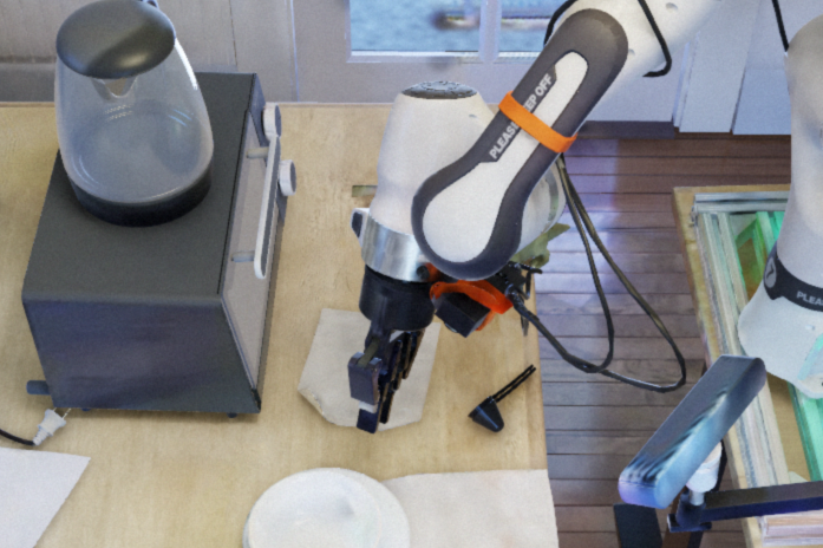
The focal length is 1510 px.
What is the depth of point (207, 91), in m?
1.699
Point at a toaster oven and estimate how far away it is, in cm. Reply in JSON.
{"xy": [132, 297], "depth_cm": 151.7}
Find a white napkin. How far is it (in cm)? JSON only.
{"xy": [24, 495], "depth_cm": 161.4}
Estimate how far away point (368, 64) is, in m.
3.189
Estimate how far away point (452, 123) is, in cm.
135.6
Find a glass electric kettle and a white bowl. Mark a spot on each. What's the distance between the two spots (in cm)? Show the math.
Glass electric kettle: pixel (132, 151), depth ~ 148.7 cm
White bowl: pixel (321, 543), depth ~ 157.9 cm
Gap in the image plane ~ 43.1 cm
Depth gap = 157.9 - 148.7 = 9.2 cm
Distance = sqrt(gap in the image plane**2 + depth gap**2) = sqrt(43.1**2 + 9.2**2) = 44.1 cm
